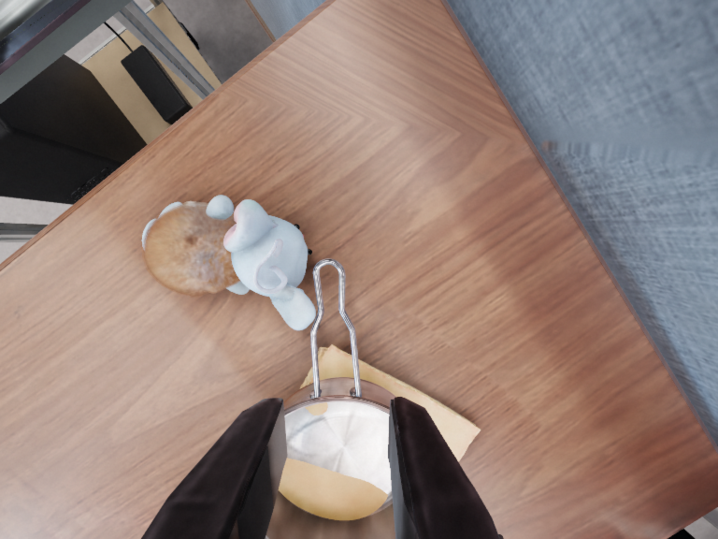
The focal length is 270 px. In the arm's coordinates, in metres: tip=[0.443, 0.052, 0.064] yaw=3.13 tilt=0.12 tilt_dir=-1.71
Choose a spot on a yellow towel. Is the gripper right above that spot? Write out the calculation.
Yellow towel: at (331, 499)
Going straight down, the gripper lands at: (344, 344)
Error right in the image ≈ -0.008 m
Error up in the image ≈ -0.090 m
Image right, in the arm's axes = (cos(yaw), sin(yaw)) = (cos(3.13), sin(3.13)) = (-1.000, 0.012)
Image up, in the arm's axes = (-sin(yaw), cos(yaw)) = (-0.012, -1.000)
Move = error right × image right + error up × image up = -0.008 × (-1.000, 0.012) + (-0.090) × (-0.012, -1.000) = (0.009, 0.090) m
Goal = tip + move = (0.443, 0.052) + (0.009, 0.090) = (0.452, 0.142) m
Distance to move = √(0.009² + 0.090²) = 0.090 m
Lined up (within 0.02 m)? 0.090 ≥ 0.02, so no
